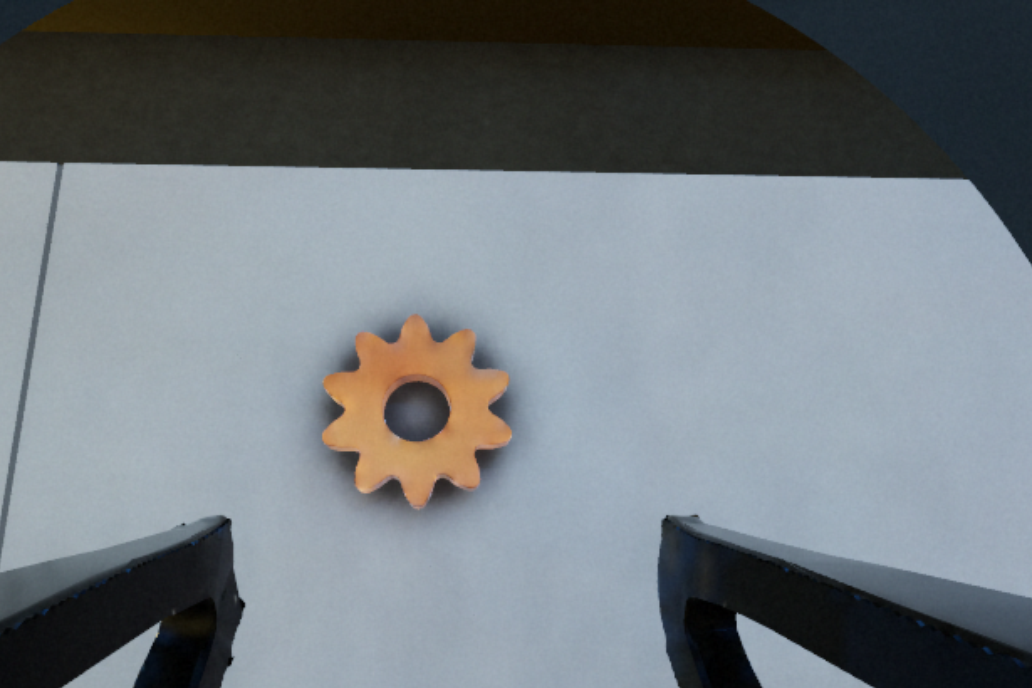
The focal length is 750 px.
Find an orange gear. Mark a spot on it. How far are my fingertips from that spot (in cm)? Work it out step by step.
Where the fingertips would meet: pixel (446, 555), depth ≈ 11.3 cm
Orange gear: pixel (457, 437), depth ≈ 21.0 cm
Ahead = object depth - fingertip depth = 21.0 - 11.3 = 9.7 cm
Right of the fingertips ≈ 0.7 cm
Down from the fingertips ≈ -1.4 cm
Total distance = sqrt(ahead^2 + right^2 + down^2) = sqrt(9.7^2 + 0.7^2 + (-1.4)^2) = 9.8 cm
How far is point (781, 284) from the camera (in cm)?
22.8
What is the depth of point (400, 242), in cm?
23.4
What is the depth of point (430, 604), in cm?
21.0
